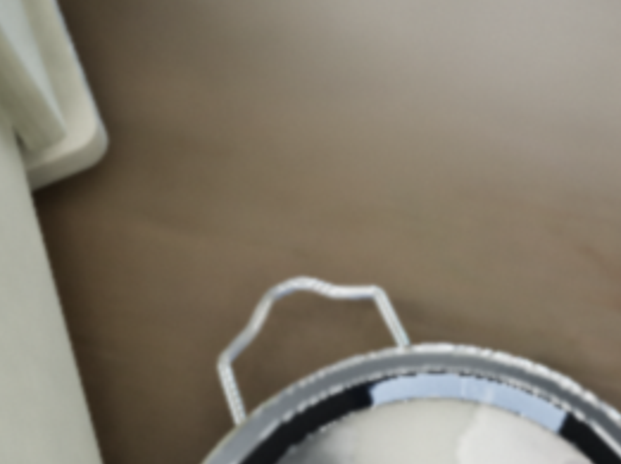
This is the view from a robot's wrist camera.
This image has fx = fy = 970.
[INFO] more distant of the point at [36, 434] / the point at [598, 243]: the point at [598, 243]
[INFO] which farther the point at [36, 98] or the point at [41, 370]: the point at [36, 98]
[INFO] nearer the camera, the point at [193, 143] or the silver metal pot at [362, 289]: the silver metal pot at [362, 289]
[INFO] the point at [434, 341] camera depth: 22 centimetres
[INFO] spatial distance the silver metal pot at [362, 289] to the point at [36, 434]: 6 centimetres
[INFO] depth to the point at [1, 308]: 18 centimetres
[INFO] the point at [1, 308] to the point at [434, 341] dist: 9 centimetres
